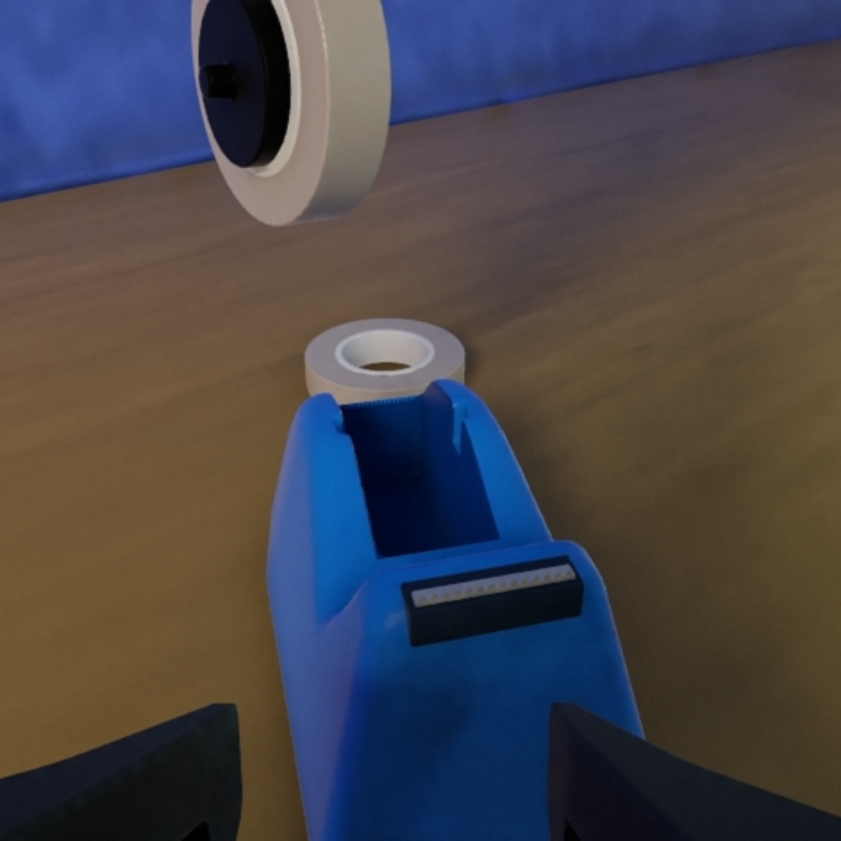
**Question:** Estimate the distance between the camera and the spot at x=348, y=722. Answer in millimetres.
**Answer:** about 140 mm

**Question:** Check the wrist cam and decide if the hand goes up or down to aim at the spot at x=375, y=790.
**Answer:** down

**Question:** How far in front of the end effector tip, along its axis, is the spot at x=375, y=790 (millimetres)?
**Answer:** about 25 mm

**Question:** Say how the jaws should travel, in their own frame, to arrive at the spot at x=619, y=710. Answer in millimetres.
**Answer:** right: 34 mm / down: 15 mm / forward: 35 mm

